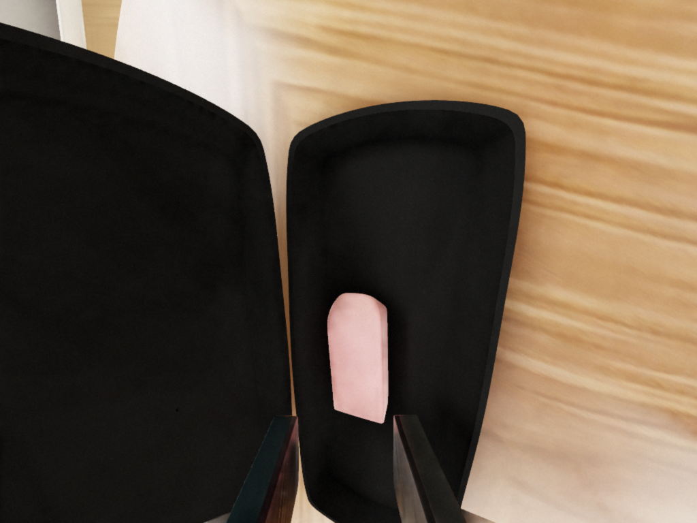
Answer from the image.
<question>Please estimate how far the pink eraser at column 361, row 340 lies from the spot at pixel column 576, row 435. Use a full sentence.</question>
<answer>The estimated distance from the spot at pixel column 576, row 435 to the pink eraser at column 361, row 340 is 9.5 centimeters.</answer>
<question>Estimate the distance from the camera to the pink eraser at column 361, row 340. Use a full sentence.</question>
<answer>Along the camera's viewing axis, the pink eraser at column 361, row 340 is 7.7 centimeters out.</answer>
<question>Work out whether the spot at pixel column 576, row 435 or the spot at pixel column 177, row 432 is the more distant one. Use a full sentence.</question>
<answer>Between the spot at pixel column 576, row 435 and the spot at pixel column 177, row 432, the greater distance from the camera belongs to the spot at pixel column 576, row 435.</answer>
<question>What distance separates the spot at pixel column 568, row 361 from the camera? Use a full sentence.</question>
<answer>From where the picture was taken, the spot at pixel column 568, row 361 is about 8.0 centimeters away.</answer>
